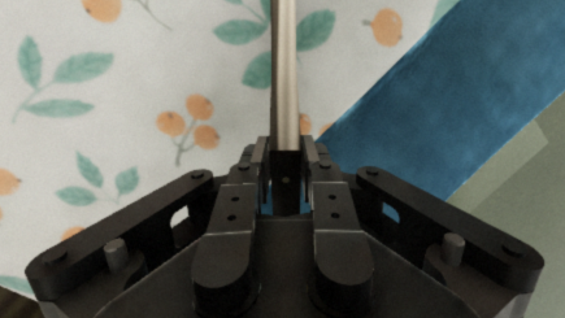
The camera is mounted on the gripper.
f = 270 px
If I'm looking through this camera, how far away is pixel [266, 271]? 2.7 inches
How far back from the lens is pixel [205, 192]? 4.2 inches
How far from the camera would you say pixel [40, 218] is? 7.9 inches
